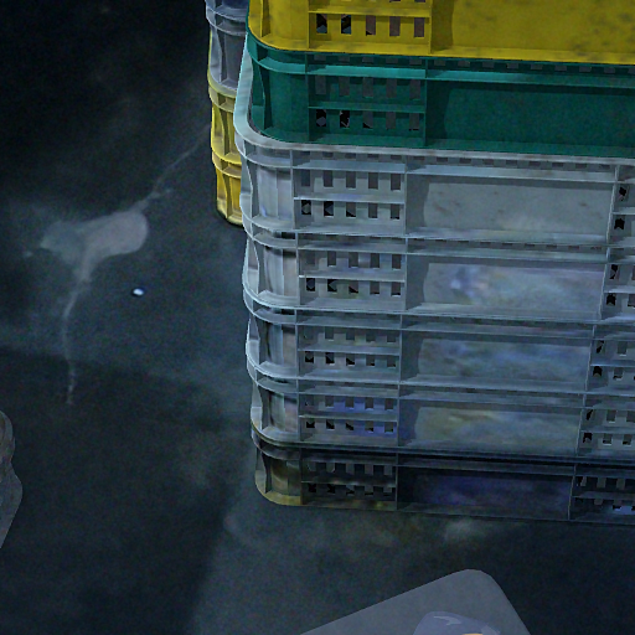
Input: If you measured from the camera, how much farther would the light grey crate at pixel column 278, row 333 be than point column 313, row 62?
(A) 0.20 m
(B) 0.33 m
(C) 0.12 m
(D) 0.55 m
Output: (B)
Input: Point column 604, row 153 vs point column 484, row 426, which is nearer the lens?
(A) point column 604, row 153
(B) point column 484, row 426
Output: (A)
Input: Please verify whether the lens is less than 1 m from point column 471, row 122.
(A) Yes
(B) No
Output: (B)
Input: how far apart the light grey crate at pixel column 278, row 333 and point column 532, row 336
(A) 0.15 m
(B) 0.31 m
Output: (B)
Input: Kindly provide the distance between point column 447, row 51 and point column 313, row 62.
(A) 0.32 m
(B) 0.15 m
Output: (B)
